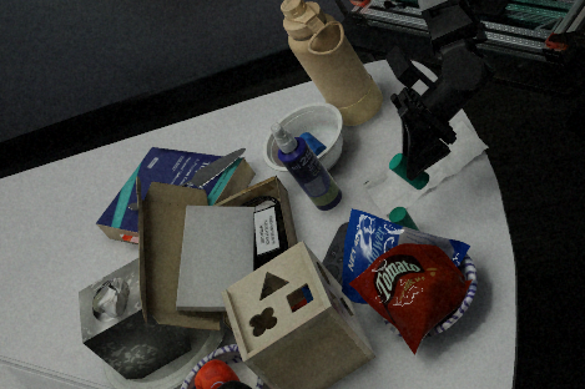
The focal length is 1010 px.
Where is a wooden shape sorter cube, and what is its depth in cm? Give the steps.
Pixel: (338, 338)
Opposite edges: (257, 269), (331, 385)
Span in pixels = sqrt((331 - 257)^2 + (385 - 269)^2) = 138 px
Actual span: about 19.8 cm
Depth = focal length * actual span / span in pixels = 1010 * 19.8 / 138 = 144.9 cm
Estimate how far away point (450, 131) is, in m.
1.482
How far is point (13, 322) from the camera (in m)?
1.807
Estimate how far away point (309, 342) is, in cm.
137.6
